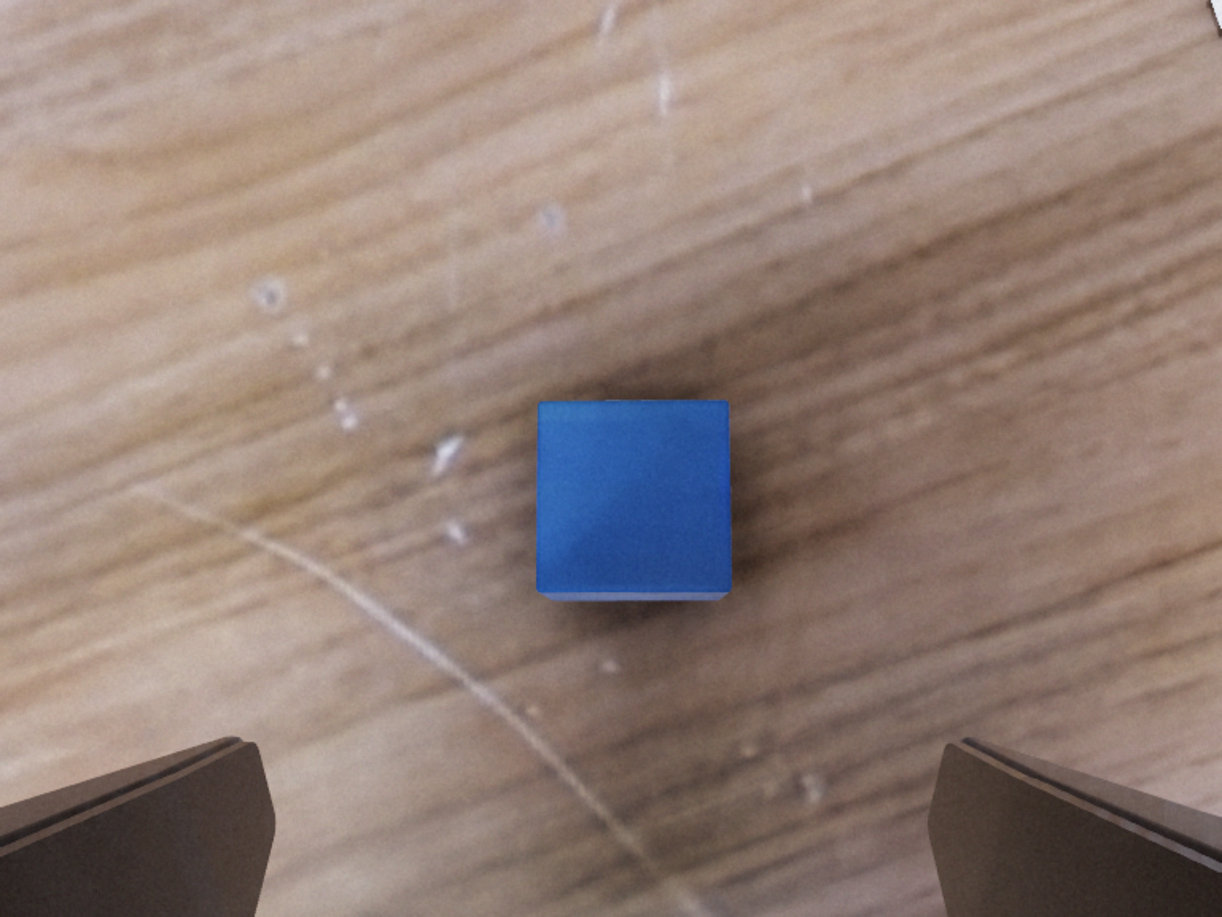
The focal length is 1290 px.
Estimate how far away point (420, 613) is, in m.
0.194
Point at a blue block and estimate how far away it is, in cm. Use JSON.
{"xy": [665, 524], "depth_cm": 16.9}
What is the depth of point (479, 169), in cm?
20.5
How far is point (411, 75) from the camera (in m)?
0.208
